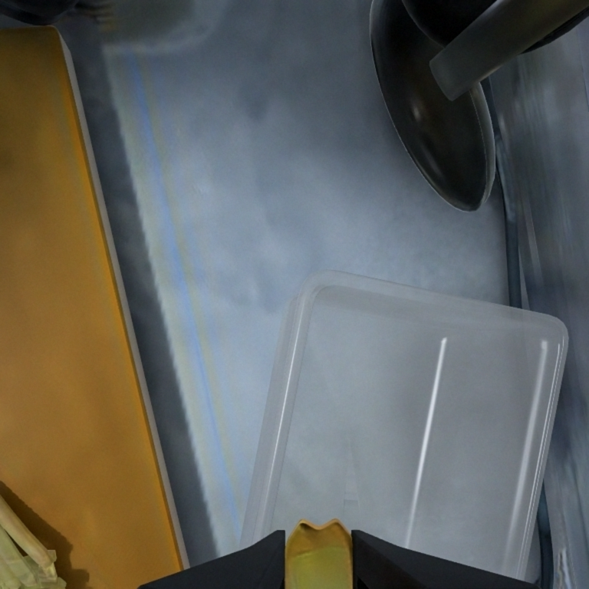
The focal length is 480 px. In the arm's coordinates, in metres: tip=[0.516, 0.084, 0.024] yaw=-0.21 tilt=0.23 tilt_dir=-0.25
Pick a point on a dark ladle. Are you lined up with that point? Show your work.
Dark ladle: at (447, 149)
Going straight down, the gripper lands at: (267, 451)
Error right in the image ≈ 0.077 m
Error up in the image ≈ 0.139 m
Image right, in the arm's axes = (cos(yaw), sin(yaw)) = (cos(-0.21), sin(-0.21)) = (0.978, -0.208)
Image up, in the arm's axes = (-sin(yaw), cos(yaw)) = (0.208, 0.978)
Move = error right · image right + error up · image up = 0.077 · (0.978, -0.208) + 0.139 · (0.208, 0.978) = (0.104, 0.120) m
Target = tip + move = (0.516, 0.084) + (0.104, 0.120) = (0.620, 0.204) m
Length of the move = √(0.104² + 0.120²) = 0.159 m
Lined up (within 0.02 m)? 0.159 ≥ 0.02, so no
